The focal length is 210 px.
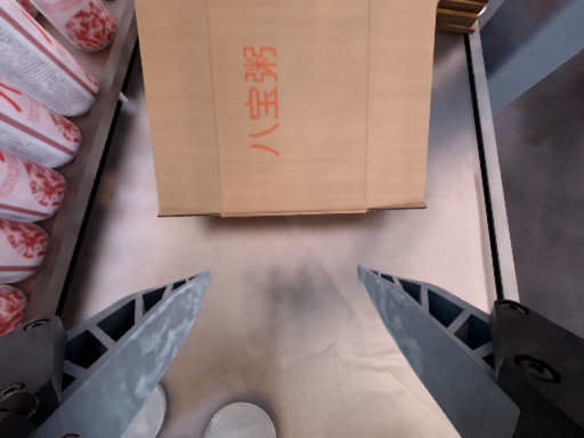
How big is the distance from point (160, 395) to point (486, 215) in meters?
0.419

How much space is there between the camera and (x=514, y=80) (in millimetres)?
386

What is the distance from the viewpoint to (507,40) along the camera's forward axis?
0.354 metres

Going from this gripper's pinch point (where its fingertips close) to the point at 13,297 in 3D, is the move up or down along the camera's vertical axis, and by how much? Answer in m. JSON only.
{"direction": "down", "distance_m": 0.041}

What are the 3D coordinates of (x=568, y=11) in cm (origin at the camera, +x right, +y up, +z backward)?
(37.1, 27.7, -28.5)

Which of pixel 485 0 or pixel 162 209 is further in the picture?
pixel 485 0

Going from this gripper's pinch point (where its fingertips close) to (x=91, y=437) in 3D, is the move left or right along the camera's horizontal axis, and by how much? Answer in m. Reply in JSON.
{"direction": "left", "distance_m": 0.042}

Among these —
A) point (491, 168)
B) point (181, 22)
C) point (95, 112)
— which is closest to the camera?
point (181, 22)

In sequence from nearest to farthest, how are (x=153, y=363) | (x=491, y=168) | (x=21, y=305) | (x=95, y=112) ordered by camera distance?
(x=153, y=363) → (x=21, y=305) → (x=95, y=112) → (x=491, y=168)

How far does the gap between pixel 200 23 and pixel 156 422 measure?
370 millimetres

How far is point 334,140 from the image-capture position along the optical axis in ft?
0.654

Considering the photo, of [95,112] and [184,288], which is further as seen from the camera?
[95,112]

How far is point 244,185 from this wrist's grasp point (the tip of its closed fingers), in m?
0.113

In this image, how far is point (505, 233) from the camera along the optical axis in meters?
0.259

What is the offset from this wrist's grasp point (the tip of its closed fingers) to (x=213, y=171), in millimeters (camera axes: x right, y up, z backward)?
(-70, 80, -78)

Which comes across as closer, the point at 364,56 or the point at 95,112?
the point at 364,56

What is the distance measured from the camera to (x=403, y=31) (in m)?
0.190

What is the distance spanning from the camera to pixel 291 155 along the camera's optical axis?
0.657 ft

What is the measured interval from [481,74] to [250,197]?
0.385m

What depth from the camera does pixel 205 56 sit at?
186 mm

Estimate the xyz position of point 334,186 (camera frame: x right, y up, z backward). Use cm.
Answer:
(4.1, 3.1, -20.6)

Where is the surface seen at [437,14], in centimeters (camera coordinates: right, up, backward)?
(20.8, 29.2, -30.3)

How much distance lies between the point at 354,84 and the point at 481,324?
0.201 meters

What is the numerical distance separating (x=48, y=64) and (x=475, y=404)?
1.270ft

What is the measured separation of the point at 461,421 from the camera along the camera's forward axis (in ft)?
0.177

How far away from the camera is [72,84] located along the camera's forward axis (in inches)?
9.37

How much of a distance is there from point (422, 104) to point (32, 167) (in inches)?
15.27
